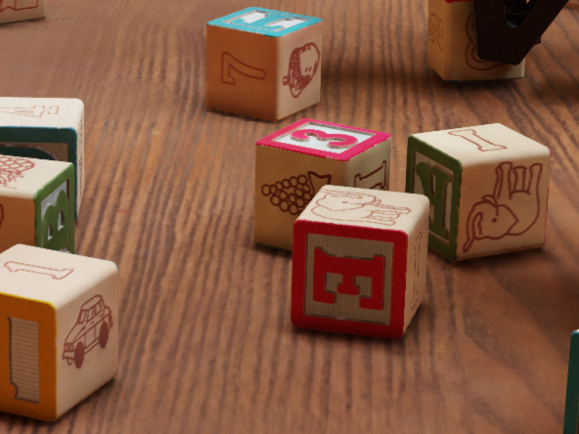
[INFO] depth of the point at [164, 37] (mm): 840
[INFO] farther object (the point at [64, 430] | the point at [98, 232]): point at [98, 232]
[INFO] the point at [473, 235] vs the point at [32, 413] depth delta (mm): 107
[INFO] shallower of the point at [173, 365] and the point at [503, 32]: point at [173, 365]
